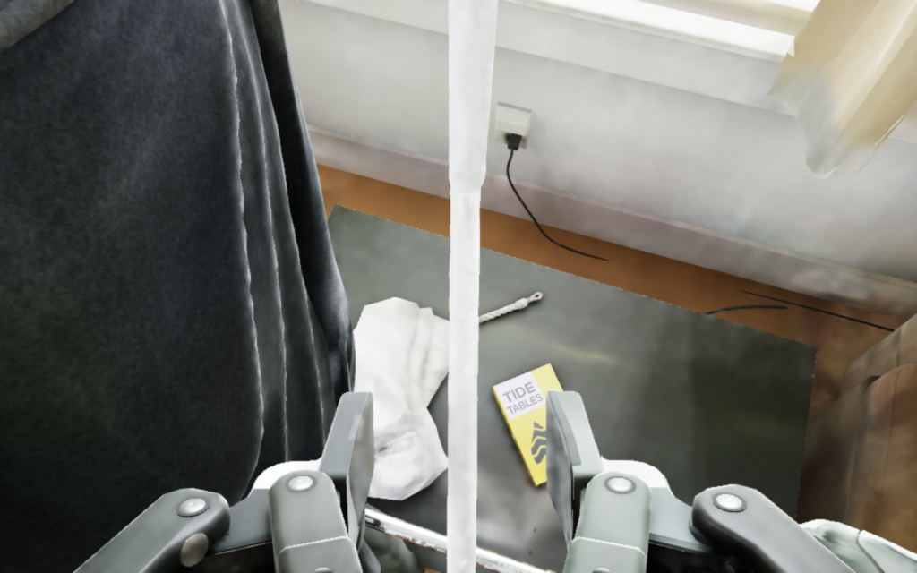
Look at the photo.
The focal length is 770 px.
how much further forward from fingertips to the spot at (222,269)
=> 20.6 cm
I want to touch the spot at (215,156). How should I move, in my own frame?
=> left by 11.7 cm; up by 3.2 cm; forward by 20.3 cm
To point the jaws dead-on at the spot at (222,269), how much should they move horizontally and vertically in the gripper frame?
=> left by 12.0 cm; down by 2.5 cm
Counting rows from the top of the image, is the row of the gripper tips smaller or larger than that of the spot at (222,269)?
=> larger
